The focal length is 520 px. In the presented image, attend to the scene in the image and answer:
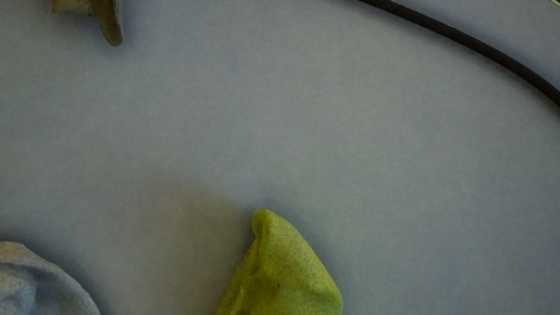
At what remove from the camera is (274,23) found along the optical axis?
27.5 cm

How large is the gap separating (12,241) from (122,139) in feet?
0.251

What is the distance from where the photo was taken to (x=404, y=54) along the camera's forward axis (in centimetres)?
28.6

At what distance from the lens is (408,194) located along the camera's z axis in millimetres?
293

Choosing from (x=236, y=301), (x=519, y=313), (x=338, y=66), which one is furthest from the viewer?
(x=519, y=313)

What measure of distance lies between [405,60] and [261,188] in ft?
0.340

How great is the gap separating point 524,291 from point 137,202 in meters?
0.220

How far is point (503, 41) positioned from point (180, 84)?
17.6 centimetres

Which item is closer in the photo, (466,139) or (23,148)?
(23,148)

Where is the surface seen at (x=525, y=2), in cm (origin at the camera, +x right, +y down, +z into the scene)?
(13.2, -8.4, 29.3)

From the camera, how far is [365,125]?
28.6 centimetres

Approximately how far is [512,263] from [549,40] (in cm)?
12.4

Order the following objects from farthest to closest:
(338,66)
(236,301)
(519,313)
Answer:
(519,313) > (338,66) > (236,301)

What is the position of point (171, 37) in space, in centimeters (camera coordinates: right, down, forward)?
(-5.7, -6.3, 26.8)

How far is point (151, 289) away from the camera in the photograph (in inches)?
10.92

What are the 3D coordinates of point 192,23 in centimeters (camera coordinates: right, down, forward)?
(-4.6, -7.0, 26.9)

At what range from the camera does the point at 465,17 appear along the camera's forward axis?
0.289m

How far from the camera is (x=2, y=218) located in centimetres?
26.3

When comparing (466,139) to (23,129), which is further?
(466,139)

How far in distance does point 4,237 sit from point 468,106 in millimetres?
257

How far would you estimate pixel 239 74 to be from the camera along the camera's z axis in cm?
27.4

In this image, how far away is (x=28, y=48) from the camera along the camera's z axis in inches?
10.16

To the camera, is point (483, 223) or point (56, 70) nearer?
point (56, 70)
